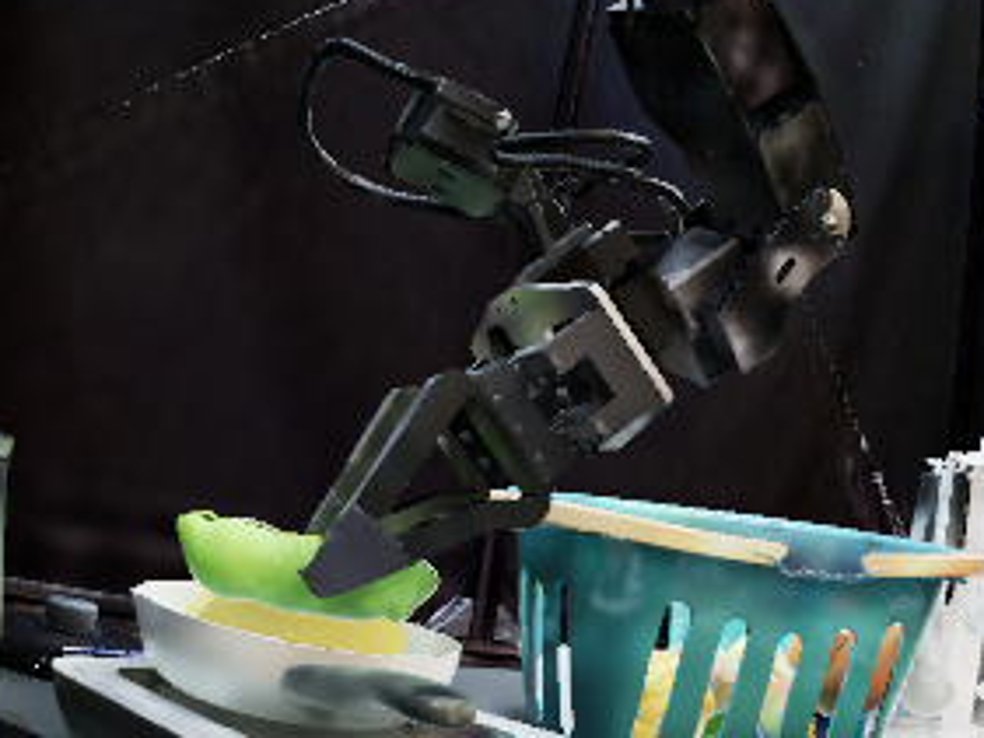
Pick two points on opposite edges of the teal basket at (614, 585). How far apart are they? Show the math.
Actual span ≈ 21.3 cm
Opposite edges: (518, 618), (913, 666)
Span in the image = √((913 − 518)² + (666 − 618)²) = 398 px
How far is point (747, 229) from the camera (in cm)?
41.3
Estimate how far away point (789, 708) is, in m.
0.508
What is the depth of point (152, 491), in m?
0.603
